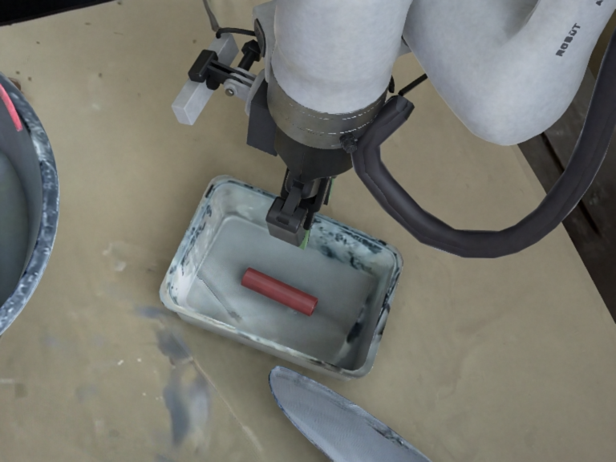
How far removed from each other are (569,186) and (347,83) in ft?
0.59

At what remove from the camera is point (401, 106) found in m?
1.14

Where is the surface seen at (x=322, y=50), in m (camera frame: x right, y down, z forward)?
(0.009, -0.121, 1.046)

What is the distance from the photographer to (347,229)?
1320 millimetres

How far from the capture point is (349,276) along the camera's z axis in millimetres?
1355

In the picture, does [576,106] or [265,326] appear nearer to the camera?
[265,326]

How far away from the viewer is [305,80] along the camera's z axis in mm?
1089

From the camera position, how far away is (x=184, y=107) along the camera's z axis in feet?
3.91

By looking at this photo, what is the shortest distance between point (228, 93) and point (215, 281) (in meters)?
0.21

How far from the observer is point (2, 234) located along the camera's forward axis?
4.002ft

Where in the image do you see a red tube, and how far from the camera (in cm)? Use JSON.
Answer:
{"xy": [293, 296], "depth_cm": 132.6}

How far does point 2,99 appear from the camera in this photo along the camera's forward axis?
1.20m

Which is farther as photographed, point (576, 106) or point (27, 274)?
point (576, 106)

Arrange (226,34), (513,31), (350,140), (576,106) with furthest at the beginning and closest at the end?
(576,106) → (226,34) → (350,140) → (513,31)

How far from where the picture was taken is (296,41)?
105.4cm

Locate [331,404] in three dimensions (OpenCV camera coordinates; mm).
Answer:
(19, 139, 1251)

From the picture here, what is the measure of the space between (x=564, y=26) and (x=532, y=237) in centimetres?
19.6

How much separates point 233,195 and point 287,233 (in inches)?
5.44
